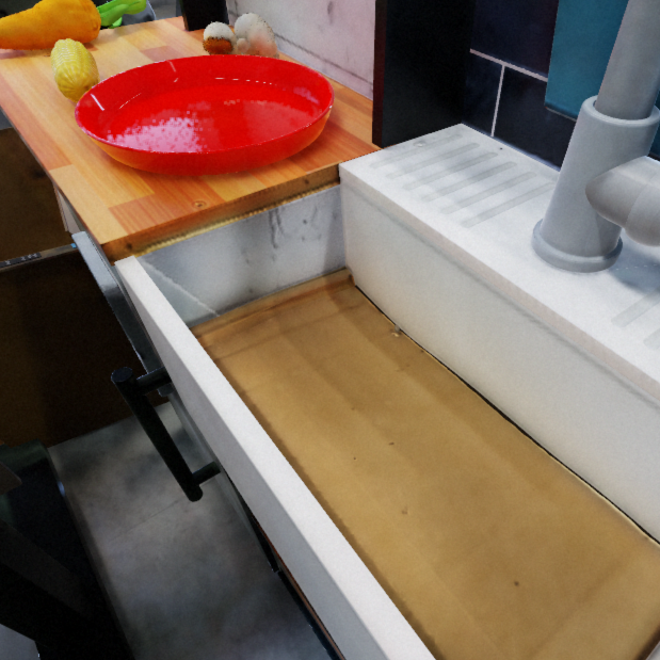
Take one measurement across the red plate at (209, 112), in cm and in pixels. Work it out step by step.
Physical span ≈ 18.0 cm
Edge pixels: (77, 123), (331, 106)
Span in the image = √((331 − 77)² + (123 − 106)²) = 255 px
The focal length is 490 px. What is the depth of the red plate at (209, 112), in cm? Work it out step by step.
Depth = focal length × physical span ÷ span in the image = 490 × 18.0 ÷ 255 = 34.6 cm
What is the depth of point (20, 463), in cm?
78.8
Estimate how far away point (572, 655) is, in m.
0.224
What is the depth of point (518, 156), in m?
0.355
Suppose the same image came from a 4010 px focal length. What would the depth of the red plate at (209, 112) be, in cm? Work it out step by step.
Depth = focal length × physical span ÷ span in the image = 4010 × 18.0 ÷ 255 = 283.1 cm
